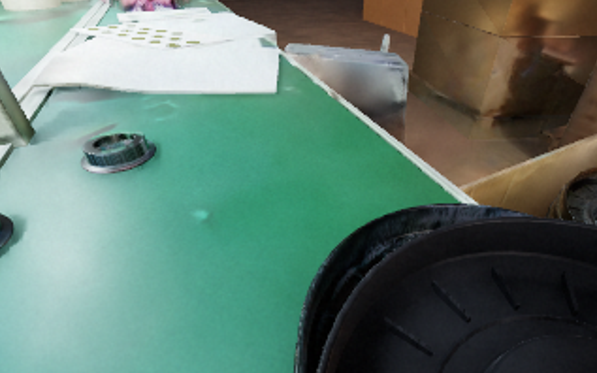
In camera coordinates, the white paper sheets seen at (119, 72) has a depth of 19.7 inches.
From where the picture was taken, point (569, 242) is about 4.1 inches away.
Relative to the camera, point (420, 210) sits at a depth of 5.9 inches.
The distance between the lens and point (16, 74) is 21.6 inches.
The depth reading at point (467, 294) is 4.2 inches.
